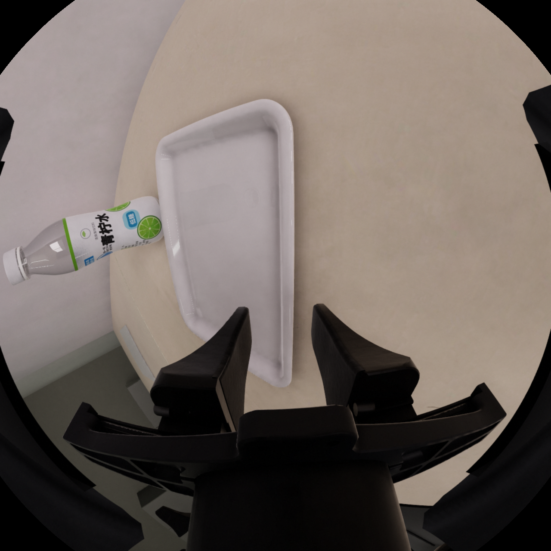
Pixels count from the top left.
lens-to-white bottle cap seen at (10, 270) distance (m):
0.138
lens-to-pixel (401, 84) distance (m):
0.085
lens-to-white tray seen at (219, 202) distance (m):
0.205
lens-to-pixel (222, 330) distance (m):
0.100
lens-to-pixel (359, 150) distance (m):
0.118
lens-to-clear bottle seen at (136, 226) distance (m):
0.255
more distant: pixel (111, 261) or pixel (193, 423):
pixel (111, 261)
depth to pixel (430, 276) (m):
0.117
